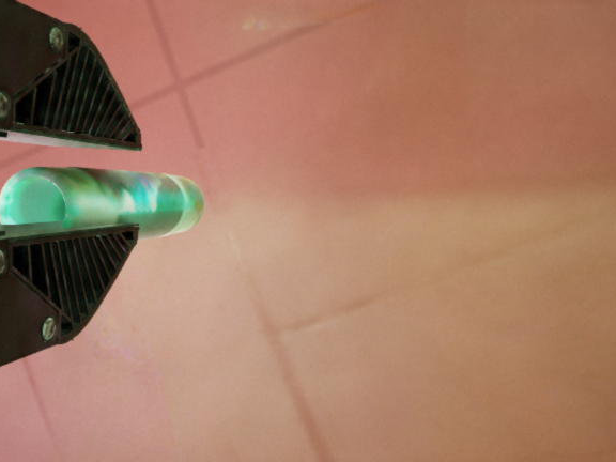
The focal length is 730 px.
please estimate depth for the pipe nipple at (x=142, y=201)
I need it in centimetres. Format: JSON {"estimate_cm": 20.5}
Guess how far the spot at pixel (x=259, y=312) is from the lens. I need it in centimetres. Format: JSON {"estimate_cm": 32.4}
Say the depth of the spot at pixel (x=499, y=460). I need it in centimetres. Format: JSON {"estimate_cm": 30.0}
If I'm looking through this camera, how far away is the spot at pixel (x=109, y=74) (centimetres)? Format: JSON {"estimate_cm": 17.4}
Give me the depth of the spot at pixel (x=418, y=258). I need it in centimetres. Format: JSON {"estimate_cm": 30.6}
